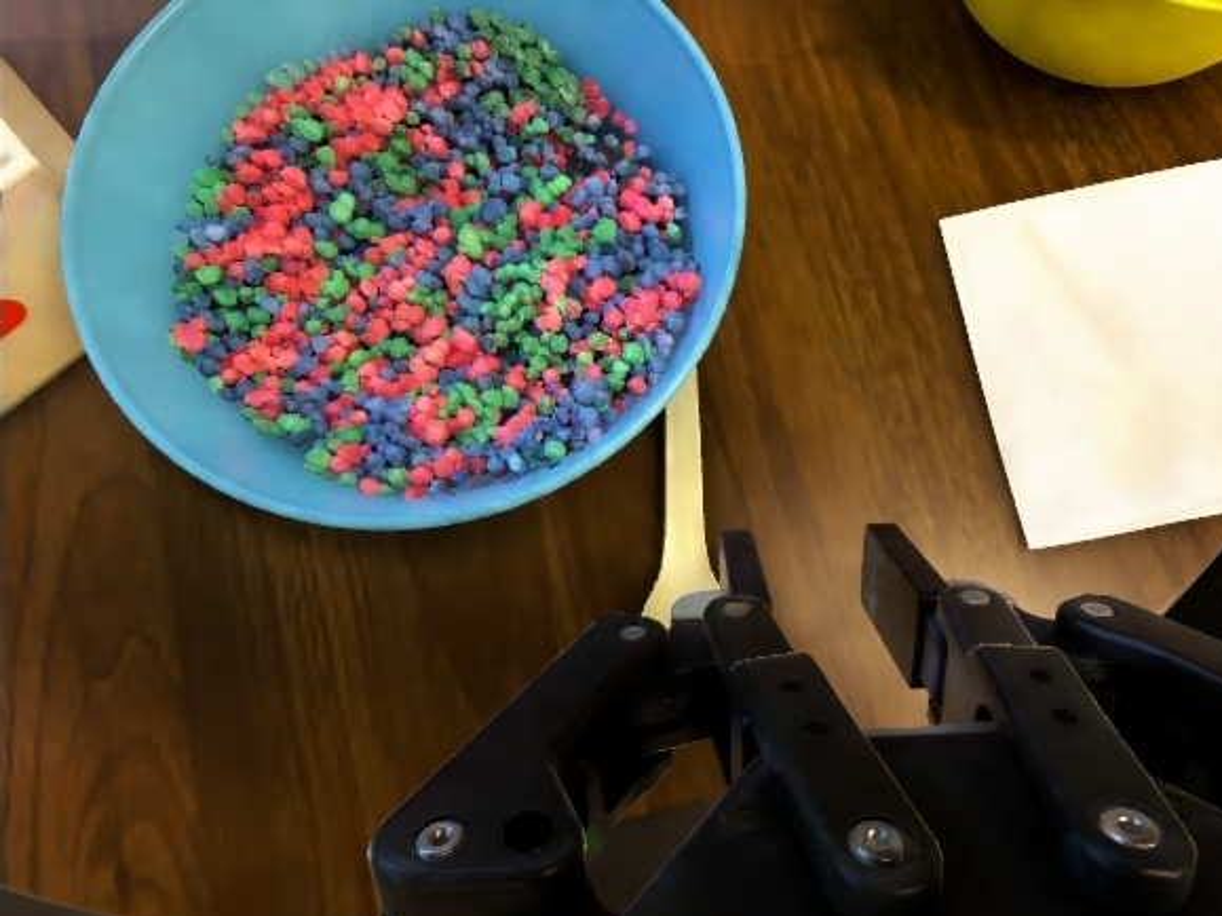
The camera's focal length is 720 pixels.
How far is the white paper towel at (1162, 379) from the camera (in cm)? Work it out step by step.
True size ≈ 12.5 cm
Edges: (1119, 179), (1193, 518)
Apparent size = √((1193 − 1119)² + (518 − 179)²) = 347 px
Distance from the camera = focal length × true size ÷ apparent size = 720 × 12.5 ÷ 347 = 25.9 cm
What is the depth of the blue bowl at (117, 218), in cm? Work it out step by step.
True size ≈ 17.2 cm
Edges: (63, 264), (738, 264)
Apparent size = 738 − 63 = 675 px
Distance from the camera = focal length × true size ÷ apparent size = 720 × 17.2 ÷ 675 = 18.3 cm
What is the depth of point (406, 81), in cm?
22.0
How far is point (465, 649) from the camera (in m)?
0.232
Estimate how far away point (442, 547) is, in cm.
23.7
